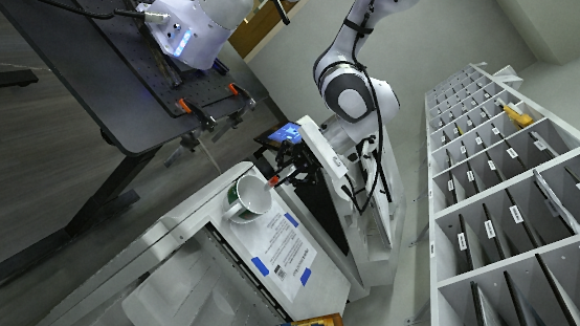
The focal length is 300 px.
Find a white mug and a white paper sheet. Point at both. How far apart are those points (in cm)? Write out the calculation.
White mug: at (246, 201), depth: about 88.4 cm
White paper sheet: at (280, 235), depth: about 92.4 cm
Offset across the image: about 14.6 cm
Depth offset = 92.4 - 88.4 = 4.0 cm
Total distance = sqrt(offset across the image^2 + depth offset^2) = sqrt(14.6^2 + 4.0^2) = 15.1 cm
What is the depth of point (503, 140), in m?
0.951
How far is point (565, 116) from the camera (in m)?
1.426
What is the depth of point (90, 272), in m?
1.342
